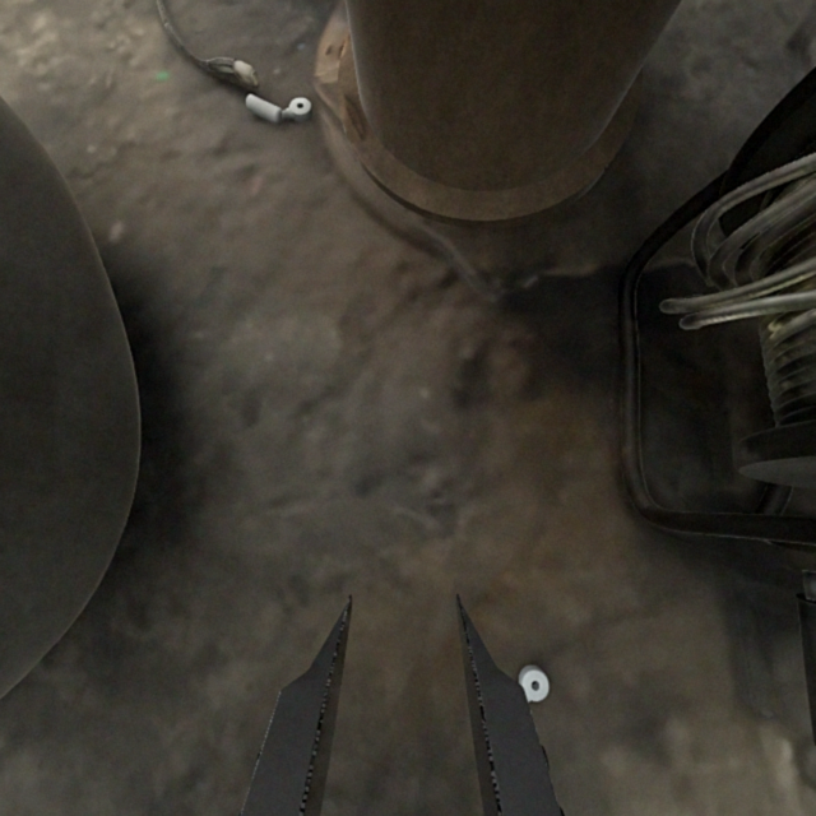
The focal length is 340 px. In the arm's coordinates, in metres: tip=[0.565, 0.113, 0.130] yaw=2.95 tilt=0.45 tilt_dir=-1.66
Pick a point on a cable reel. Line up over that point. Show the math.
Cable reel: pixel (777, 176)
Where the gripper would land: (417, 507)
Gap right in the image: about 0.216 m
Gap up in the image: about 0.211 m
Image right, in the arm's axes = (cos(yaw), sin(yaw)) = (cos(2.95), sin(2.95)) = (-0.982, 0.190)
Image up, in the arm's axes = (-sin(yaw), cos(yaw)) = (-0.190, -0.982)
Move = gap right * image right + gap up * image up = 0.216 * (-0.982, 0.190) + 0.211 * (-0.190, -0.982) = (-0.252, -0.166) m
Target = tip + move = (0.565, 0.113) + (-0.252, -0.166) = (0.313, -0.053) m
Length of the move = sqrt((-0.252)^2 + (-0.166)^2) = 0.302 m
Lined up already (within 0.02 m)? 0.302 >= 0.02, so no
